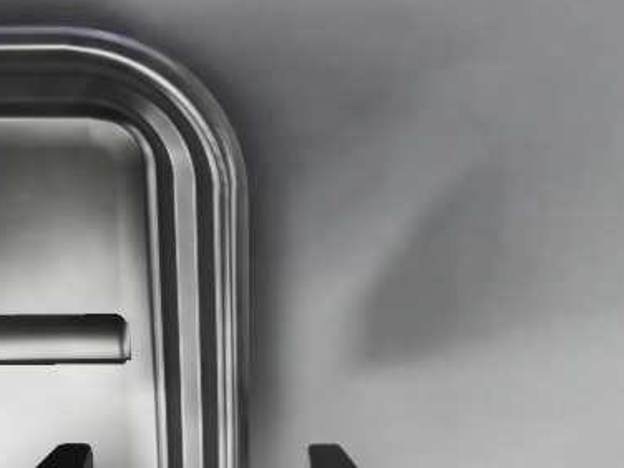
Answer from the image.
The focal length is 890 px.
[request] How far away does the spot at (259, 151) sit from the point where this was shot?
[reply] 12 centimetres.
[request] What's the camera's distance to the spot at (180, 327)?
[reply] 12 centimetres.
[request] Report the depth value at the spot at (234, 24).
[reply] 11 centimetres.
